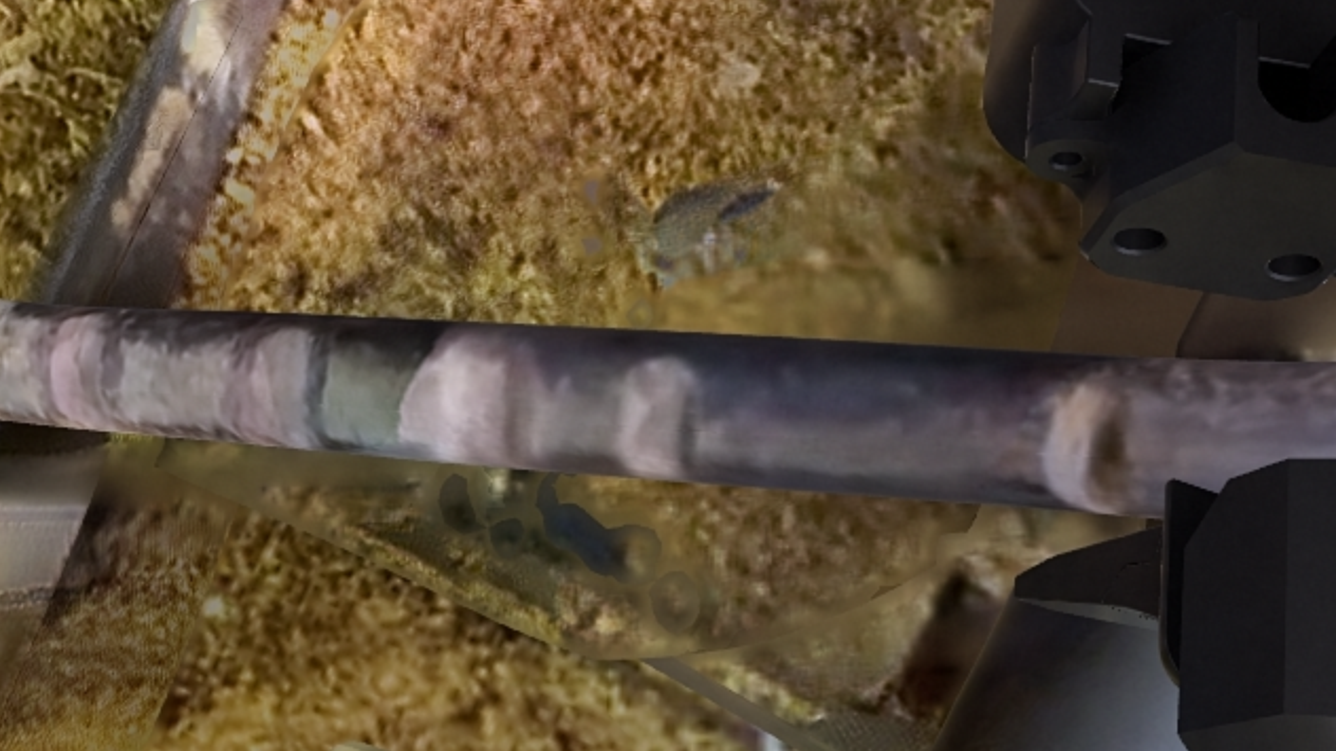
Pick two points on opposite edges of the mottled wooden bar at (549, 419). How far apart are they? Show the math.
True span ≈ 3.6 cm
Opposite edges: (547, 471), (555, 325)
Span in pixels = √((555 - 547)² + (471 - 325)²) = 146 px
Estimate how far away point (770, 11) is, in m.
0.57
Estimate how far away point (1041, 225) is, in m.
0.52
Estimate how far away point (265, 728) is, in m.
0.88
